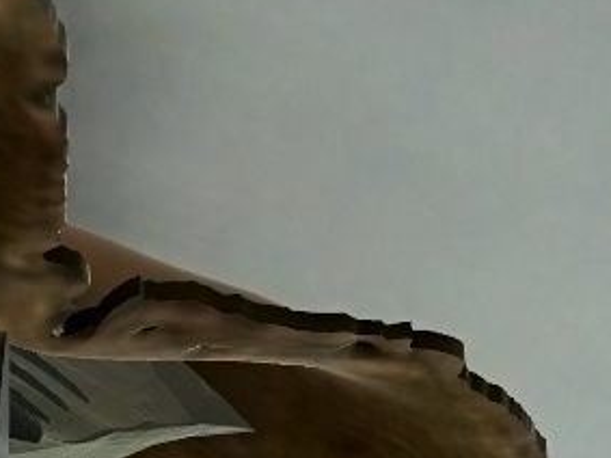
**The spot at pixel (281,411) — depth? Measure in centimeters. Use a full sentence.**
Measured from the camera, the spot at pixel (281,411) is 30.8 cm away.

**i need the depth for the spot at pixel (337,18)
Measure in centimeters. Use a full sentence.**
Along the camera's viewing axis, the spot at pixel (337,18) is 27.6 cm out.

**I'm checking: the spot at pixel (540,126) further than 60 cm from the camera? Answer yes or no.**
No.

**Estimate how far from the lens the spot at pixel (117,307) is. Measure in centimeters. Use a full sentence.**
The spot at pixel (117,307) lies at roughly 24.6 cm from the camera.

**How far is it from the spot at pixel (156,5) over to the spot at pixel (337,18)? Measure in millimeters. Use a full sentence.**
The Euclidean distance from the spot at pixel (156,5) to the spot at pixel (337,18) measures 25 mm.

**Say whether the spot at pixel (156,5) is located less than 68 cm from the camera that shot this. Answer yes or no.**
Yes.

